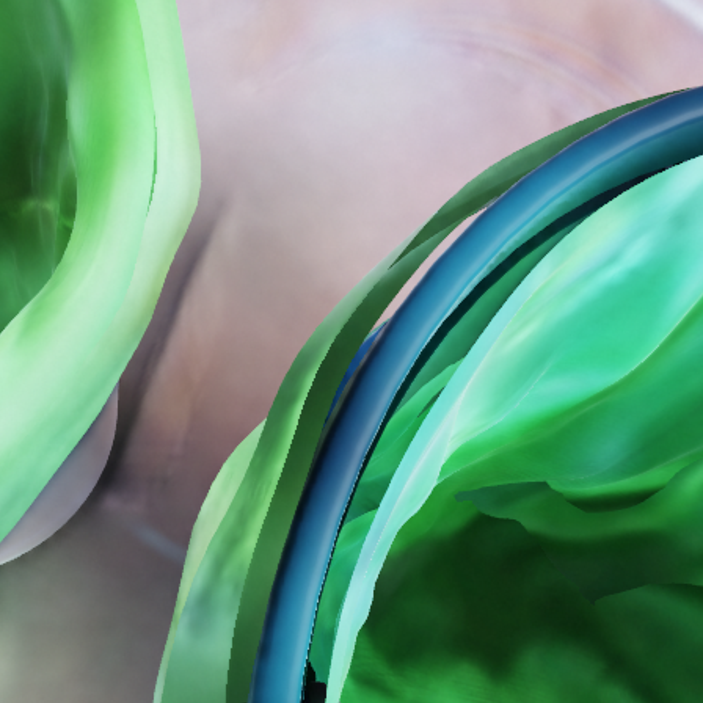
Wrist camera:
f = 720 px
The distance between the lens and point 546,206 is 12 centimetres.
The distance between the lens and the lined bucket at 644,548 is 33 centimetres.
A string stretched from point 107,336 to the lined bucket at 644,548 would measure 27 centimetres.
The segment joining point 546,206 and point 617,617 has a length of 29 centimetres.
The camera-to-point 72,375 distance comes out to 14 centimetres.
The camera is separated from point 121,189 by 15 centimetres.
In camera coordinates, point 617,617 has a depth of 35 centimetres.
